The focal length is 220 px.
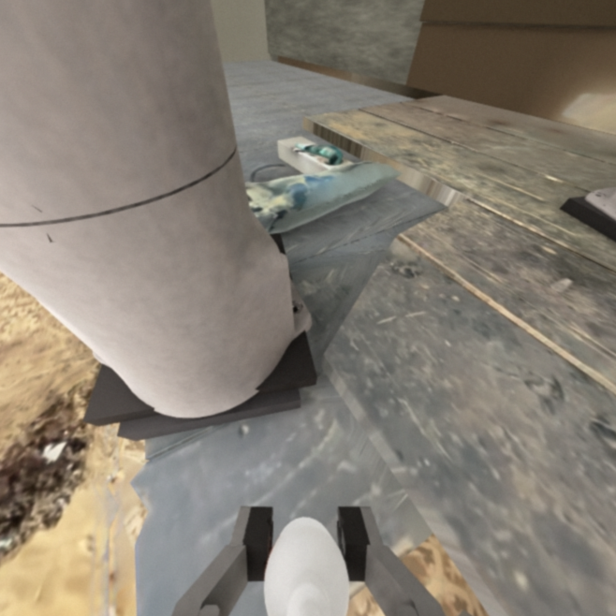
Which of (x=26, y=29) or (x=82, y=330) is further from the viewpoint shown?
(x=82, y=330)

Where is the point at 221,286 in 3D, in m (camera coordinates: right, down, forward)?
(-0.043, -0.008, 0.106)

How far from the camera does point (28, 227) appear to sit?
59 mm

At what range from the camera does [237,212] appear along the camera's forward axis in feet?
0.335

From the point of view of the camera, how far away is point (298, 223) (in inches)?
14.59

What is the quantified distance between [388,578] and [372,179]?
0.421 m

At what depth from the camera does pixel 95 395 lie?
154 mm

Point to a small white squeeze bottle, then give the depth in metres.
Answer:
[297,586], 0.056 metres

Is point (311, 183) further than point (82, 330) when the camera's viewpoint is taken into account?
Yes

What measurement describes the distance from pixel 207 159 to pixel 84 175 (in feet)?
0.115

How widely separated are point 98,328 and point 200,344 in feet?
0.138

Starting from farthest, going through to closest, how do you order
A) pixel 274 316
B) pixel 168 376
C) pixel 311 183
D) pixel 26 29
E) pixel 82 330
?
pixel 311 183 → pixel 274 316 → pixel 168 376 → pixel 82 330 → pixel 26 29

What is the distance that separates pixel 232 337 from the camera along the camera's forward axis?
0.128 m

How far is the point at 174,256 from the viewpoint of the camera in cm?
8.2

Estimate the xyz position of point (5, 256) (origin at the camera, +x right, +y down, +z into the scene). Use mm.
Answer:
(-94, -15, 66)

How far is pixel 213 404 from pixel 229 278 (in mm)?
97

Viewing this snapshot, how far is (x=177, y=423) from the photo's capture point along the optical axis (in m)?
0.159

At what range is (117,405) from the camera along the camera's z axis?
0.493 ft
